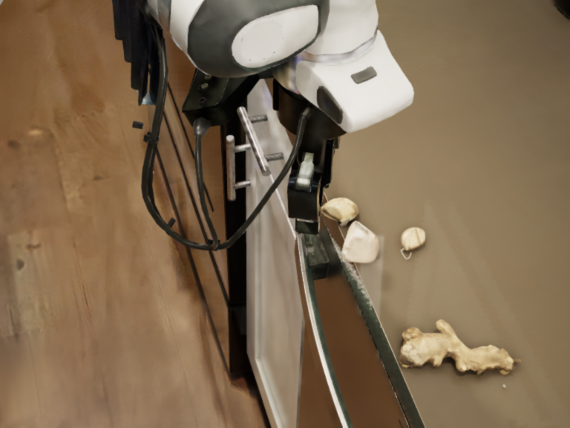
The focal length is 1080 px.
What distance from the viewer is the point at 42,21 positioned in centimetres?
284.0

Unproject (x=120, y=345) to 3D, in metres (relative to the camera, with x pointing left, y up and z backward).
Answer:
(0.326, -0.260, -2.140)

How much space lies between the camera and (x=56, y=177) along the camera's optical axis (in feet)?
8.04

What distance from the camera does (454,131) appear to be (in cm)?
123.4

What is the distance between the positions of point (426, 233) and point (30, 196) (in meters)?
1.47

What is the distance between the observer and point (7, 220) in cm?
236.0

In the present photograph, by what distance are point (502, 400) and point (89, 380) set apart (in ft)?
4.08

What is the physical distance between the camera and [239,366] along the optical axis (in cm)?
204.8

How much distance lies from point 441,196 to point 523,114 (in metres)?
0.17

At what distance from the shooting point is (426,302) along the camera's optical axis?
1.06 m

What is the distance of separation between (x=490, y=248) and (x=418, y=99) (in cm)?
23.7

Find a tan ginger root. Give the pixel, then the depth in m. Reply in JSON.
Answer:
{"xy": [429, 346], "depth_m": 1.003}

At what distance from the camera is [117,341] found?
2.15 m

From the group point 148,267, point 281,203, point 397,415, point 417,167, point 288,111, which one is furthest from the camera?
point 148,267

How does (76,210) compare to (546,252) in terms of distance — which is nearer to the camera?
(546,252)

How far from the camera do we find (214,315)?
6.916ft

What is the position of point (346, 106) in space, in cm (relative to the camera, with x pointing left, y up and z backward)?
(-4.7, 8.2, -82.8)

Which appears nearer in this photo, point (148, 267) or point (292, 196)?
point (292, 196)
